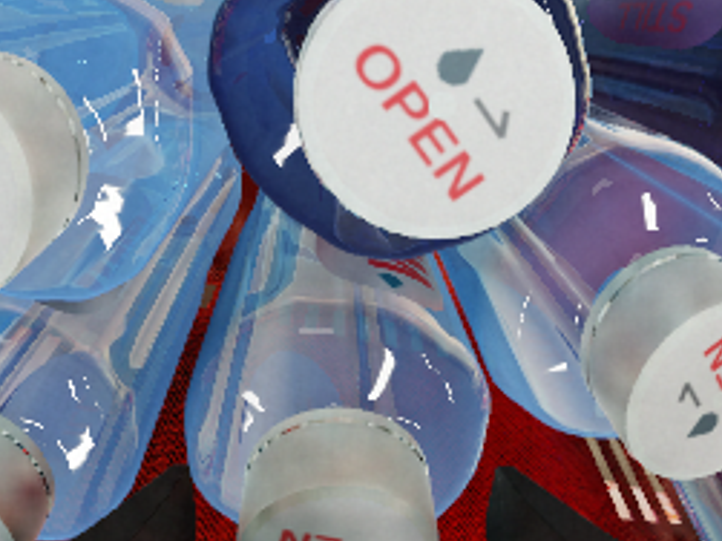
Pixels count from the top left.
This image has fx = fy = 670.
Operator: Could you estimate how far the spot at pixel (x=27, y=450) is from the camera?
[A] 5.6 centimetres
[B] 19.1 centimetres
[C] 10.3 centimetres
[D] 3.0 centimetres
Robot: C
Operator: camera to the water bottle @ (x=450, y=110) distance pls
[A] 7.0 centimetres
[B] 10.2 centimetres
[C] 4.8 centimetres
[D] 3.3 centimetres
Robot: A
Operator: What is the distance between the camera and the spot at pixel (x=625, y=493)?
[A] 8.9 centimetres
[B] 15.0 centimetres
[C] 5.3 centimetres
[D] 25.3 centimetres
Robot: D
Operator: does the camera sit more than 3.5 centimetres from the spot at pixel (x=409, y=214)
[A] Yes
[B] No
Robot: A
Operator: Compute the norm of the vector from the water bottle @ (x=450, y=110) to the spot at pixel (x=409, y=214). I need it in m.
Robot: 0.012 metres
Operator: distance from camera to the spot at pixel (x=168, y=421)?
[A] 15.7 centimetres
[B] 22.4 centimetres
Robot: B
